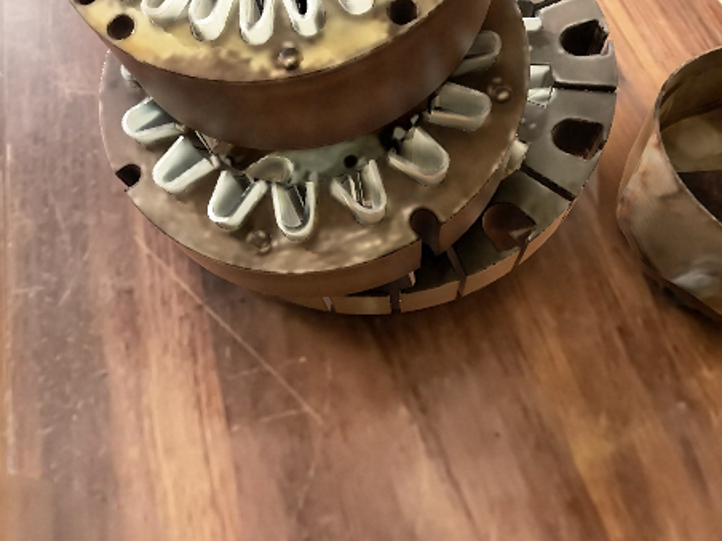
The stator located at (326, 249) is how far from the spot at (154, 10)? Around 56 mm, point to point.
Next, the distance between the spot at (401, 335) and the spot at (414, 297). Around 23 mm, point to point.
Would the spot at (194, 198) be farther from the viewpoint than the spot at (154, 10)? yes
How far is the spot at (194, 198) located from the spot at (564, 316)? It comes to 117 mm.
